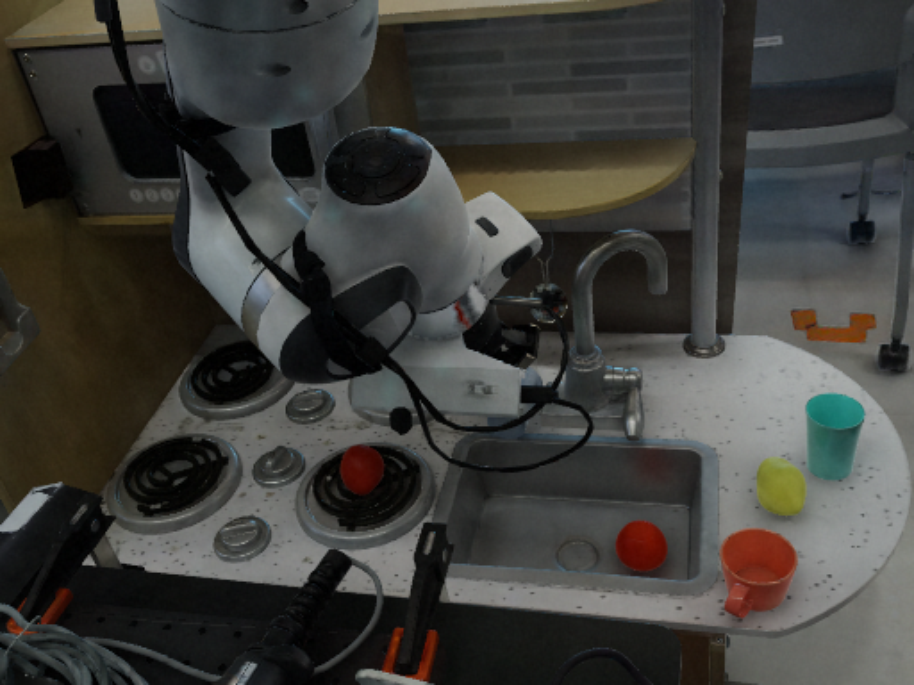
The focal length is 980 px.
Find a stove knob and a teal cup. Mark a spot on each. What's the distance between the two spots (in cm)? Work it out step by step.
Stove knob: at (241, 539), depth ≈ 89.7 cm
Teal cup: at (832, 443), depth ≈ 84.4 cm
Gap across the image ≈ 52.9 cm
Depth gap = 89.7 - 84.4 = 5.3 cm
Straight-line distance = √(gap across the image² + depth gap²) = √(52.9² + 5.3²) = 53.2 cm
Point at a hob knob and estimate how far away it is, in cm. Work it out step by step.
Position in the image: (282, 457)
Opposite edges: (265, 476), (289, 451)
Size in pixels = √((289 - 265)² + (476 - 451)²) = 35 px
Actual size ≈ 3.5 cm
Depth = focal length · actual size / size in pixels = 980 · 3.5 / 35 = 98.0 cm
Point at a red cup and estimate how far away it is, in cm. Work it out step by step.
Position in the image: (766, 571)
Opposite edges: (755, 528), (764, 611)
Size in pixels = √((764 - 755)² + (611 - 528)²) = 83 px
Actual size ≈ 6.5 cm
Depth = focal length · actual size / size in pixels = 980 · 6.5 / 83 = 76.7 cm
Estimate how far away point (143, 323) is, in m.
1.066
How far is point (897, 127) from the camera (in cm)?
154.1
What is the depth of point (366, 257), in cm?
63.2
